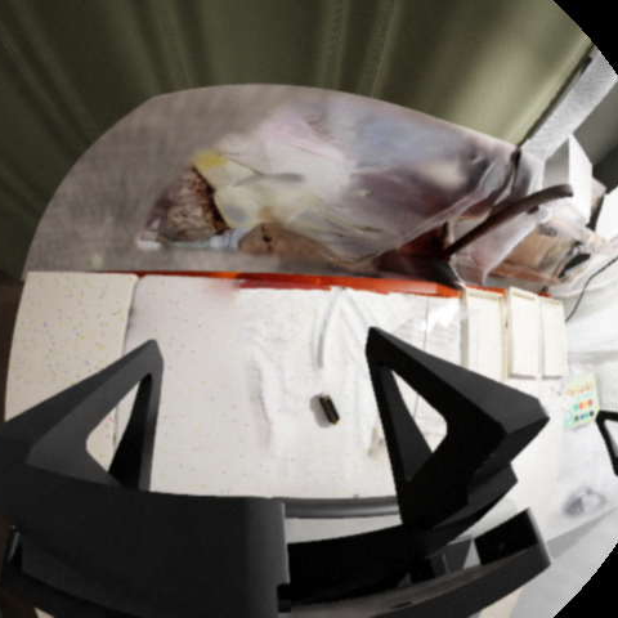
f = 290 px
1. With respect to the gripper, is the spot at (289, 510) located on the left or on the right?
right
2. How far ahead of your fingertips is the spot at (289, 510), counting only the way the gripper faces? (in cm) Leave out the unit.
5.0
